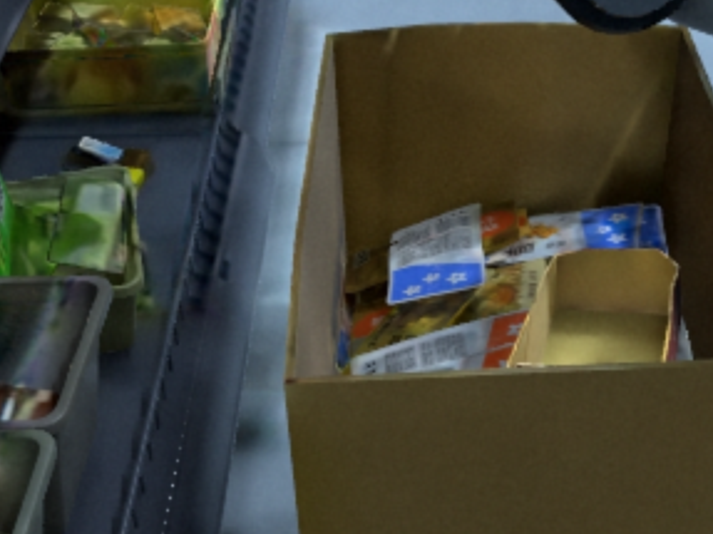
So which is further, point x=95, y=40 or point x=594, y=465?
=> Point x=95, y=40
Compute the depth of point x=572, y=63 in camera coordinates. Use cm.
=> 94 cm
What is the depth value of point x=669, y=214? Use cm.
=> 96 cm
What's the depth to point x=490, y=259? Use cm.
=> 96 cm
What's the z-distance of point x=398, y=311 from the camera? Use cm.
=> 92 cm
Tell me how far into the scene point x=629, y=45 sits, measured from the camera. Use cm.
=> 93 cm
